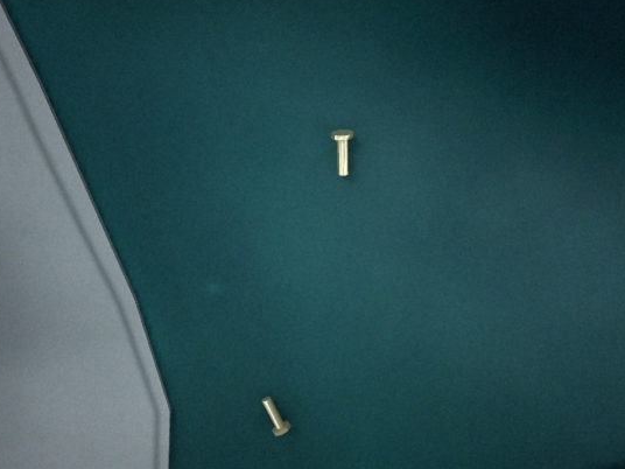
What's the depth to the small metal fastener seen at (273, 413)? [centimeters]

13.9

What's the depth to pixel (5, 156)? [centimeters]

11.8

What's the depth to pixel (57, 161)? [centimeters]

11.9

What's the depth to pixel (8, 313)? [centimeters]

12.8

What's the depth to pixel (2, 383)? [centimeters]

13.3

What's the depth to pixel (151, 404)? [centimeters]

13.7

Estimate how far pixel (6, 238) lies from the small metal fastener seen at (273, 413) in the physical scene. [centimeters]

7.0

